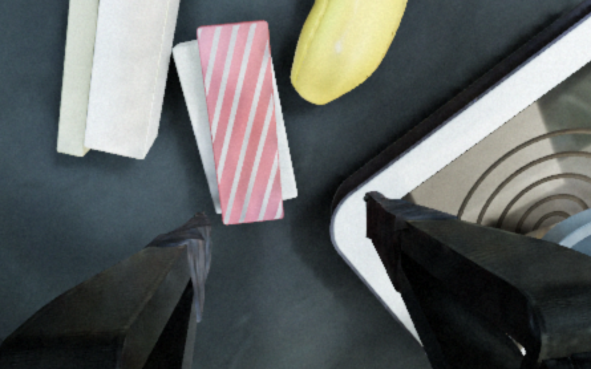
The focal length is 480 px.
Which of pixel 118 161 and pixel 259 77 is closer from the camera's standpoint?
pixel 259 77

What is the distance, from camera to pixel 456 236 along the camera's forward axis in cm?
10.6

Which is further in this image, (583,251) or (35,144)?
(35,144)

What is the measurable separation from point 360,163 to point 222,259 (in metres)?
0.08

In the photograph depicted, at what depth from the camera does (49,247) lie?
8.86 inches

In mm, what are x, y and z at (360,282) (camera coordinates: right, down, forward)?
(33, 51, 252)

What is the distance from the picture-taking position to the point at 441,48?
21.7 cm

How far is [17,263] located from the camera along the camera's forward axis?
22.5 centimetres

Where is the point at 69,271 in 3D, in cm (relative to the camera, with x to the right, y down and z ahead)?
(-11.1, 4.3, 23.0)

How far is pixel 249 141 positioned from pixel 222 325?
0.12 m

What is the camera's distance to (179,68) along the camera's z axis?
0.18 m

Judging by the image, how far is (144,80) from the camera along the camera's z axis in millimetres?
171

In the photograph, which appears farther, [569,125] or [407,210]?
[569,125]

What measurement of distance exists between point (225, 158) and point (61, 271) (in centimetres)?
11.1

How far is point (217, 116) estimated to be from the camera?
0.590 ft

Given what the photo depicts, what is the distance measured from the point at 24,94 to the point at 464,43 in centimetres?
18.8

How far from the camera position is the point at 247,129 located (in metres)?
0.18
